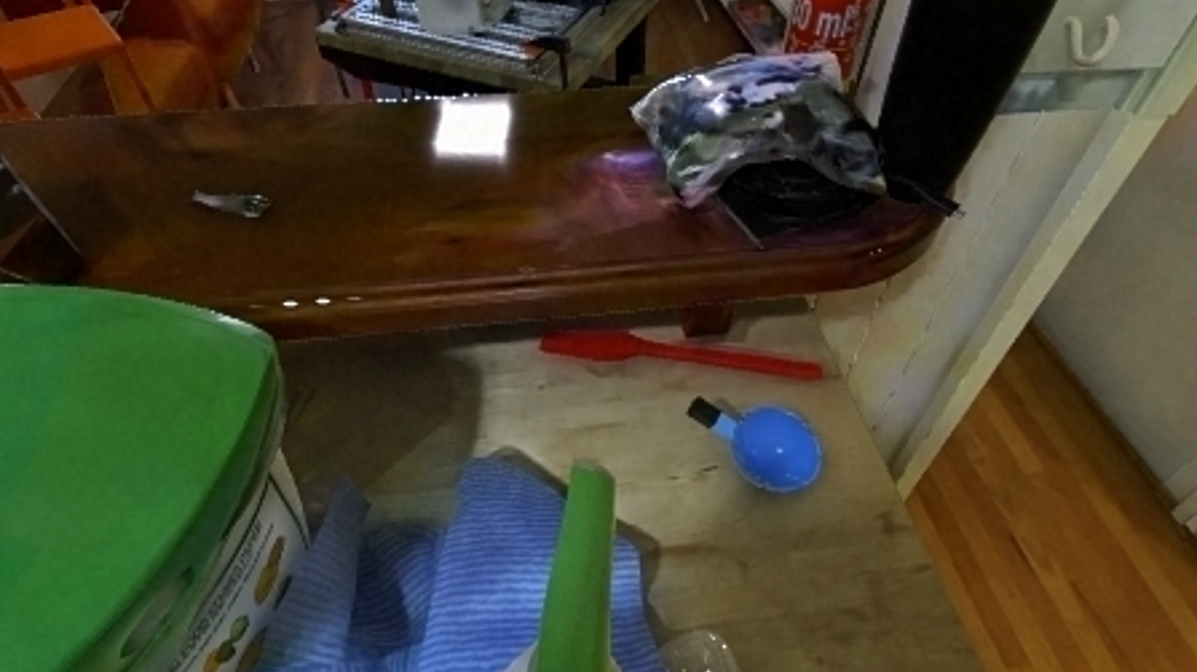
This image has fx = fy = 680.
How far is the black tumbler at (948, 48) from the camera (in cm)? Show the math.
Real span ≈ 8.5 cm
Opposite edges: (902, 25), (1014, 81)
Apparent span = sqrt((1014 - 902)^2 + (81 - 25)^2) = 125 px
Depth = focal length * real span / apparent span = 680 * 8.5 / 125 = 46.2 cm
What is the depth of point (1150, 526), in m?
1.550
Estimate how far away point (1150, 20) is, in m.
0.581
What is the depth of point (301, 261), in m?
0.487
